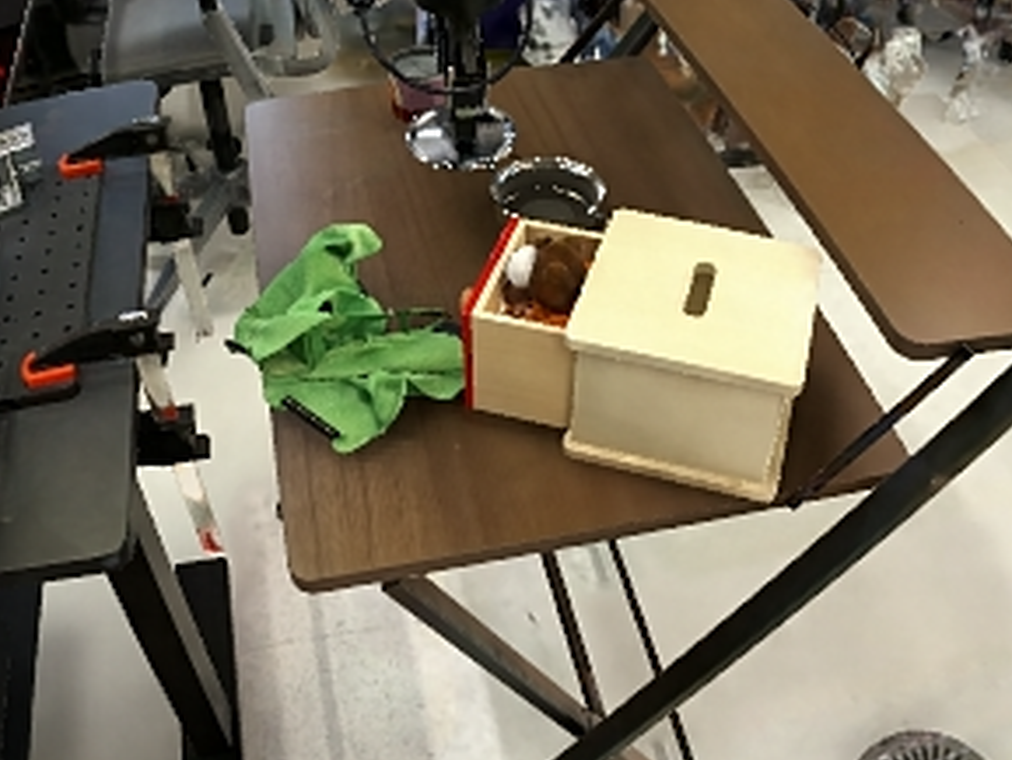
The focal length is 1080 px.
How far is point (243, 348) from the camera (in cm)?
78.9
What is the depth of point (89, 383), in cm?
70.6
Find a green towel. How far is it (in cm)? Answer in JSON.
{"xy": [337, 372], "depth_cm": 78.5}
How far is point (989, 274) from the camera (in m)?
0.691
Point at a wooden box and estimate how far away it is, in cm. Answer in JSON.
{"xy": [635, 365], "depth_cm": 67.4}
